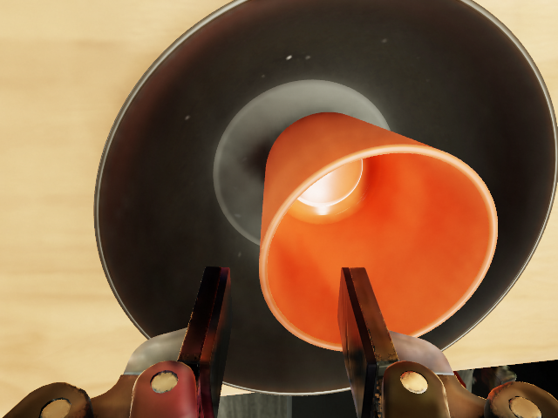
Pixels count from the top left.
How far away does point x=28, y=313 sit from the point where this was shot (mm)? about 225 mm
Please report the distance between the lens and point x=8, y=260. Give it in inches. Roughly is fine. about 8 in
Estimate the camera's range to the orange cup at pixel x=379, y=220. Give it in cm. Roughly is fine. about 19 cm
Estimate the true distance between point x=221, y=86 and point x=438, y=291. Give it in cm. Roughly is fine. about 12 cm
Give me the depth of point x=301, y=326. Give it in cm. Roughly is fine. about 14 cm
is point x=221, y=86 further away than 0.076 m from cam yes
